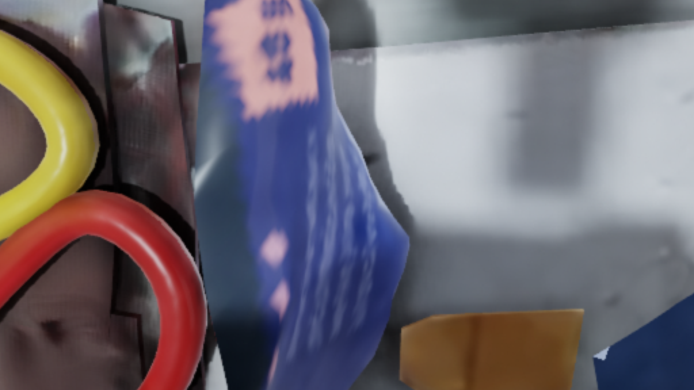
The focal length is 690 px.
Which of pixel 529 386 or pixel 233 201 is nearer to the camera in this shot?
pixel 233 201

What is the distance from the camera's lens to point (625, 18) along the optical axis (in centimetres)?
14.3

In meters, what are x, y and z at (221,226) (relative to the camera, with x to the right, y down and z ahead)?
(-0.019, 0.005, 0.101)

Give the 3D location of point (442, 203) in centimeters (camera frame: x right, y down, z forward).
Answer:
(2.1, 0.2, 15.3)

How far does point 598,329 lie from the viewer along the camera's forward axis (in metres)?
0.156

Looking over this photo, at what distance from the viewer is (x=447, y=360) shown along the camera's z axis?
159mm

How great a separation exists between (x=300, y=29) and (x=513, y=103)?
6.1 cm

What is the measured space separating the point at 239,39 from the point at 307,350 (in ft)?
0.201

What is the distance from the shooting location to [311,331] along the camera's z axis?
12.9 centimetres

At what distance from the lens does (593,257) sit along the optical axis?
0.498ft

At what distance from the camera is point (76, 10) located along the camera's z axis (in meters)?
0.148

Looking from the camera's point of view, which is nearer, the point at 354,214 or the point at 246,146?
the point at 246,146

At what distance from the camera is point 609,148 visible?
0.146 metres

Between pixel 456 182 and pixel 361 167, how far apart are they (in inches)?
1.18

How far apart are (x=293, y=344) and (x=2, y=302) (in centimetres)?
7.5

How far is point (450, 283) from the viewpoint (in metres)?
0.157

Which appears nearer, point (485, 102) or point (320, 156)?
point (320, 156)
